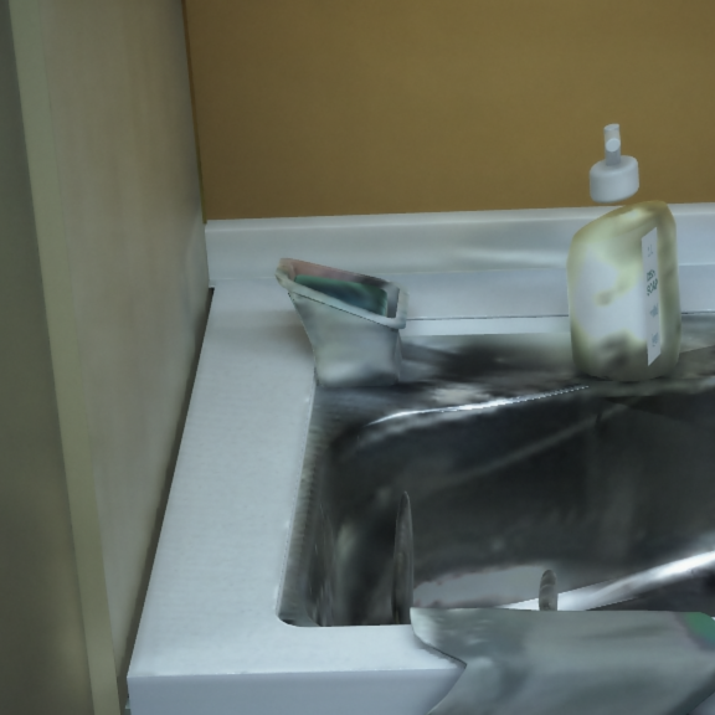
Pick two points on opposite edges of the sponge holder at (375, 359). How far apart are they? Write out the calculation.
Actual span: about 9.5 cm
Opposite edges: (330, 387), (343, 270)
Span in pixels = sqrt((343 - 330)^2 + (387 - 270)^2) = 118 px
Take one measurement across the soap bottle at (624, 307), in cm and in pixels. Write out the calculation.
Actual span: about 13.3 cm
Opposite edges: (619, 207), (628, 380)
Span in pixels = sqrt((628 - 619)^2 + (380 - 207)^2) = 173 px
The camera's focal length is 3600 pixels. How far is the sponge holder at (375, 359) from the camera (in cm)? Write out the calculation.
Distance = focal length * actual span / span in pixels = 3600 * 9.5 / 118 = 289.8 cm
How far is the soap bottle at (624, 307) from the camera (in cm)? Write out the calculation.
Distance = focal length * actual span / span in pixels = 3600 * 13.3 / 173 = 276.8 cm
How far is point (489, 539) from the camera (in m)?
2.772
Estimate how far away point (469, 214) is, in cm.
288.6
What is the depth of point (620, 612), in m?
2.392
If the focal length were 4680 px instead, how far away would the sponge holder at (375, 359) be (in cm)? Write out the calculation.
Distance = focal length * actual span / span in pixels = 4680 * 9.5 / 118 = 376.8 cm
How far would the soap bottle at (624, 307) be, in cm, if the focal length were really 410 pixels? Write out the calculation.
Distance = focal length * actual span / span in pixels = 410 * 13.3 / 173 = 31.5 cm
